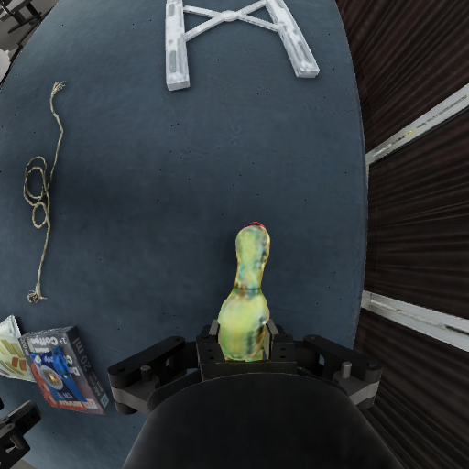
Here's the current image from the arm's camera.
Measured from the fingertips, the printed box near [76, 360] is 209 millimeters away.
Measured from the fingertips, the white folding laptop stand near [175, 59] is 323 millimeters away.
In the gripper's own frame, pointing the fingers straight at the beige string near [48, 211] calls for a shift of 252 millimeters to the left and 112 millimeters up.
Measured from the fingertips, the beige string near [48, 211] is 282 millimeters away.
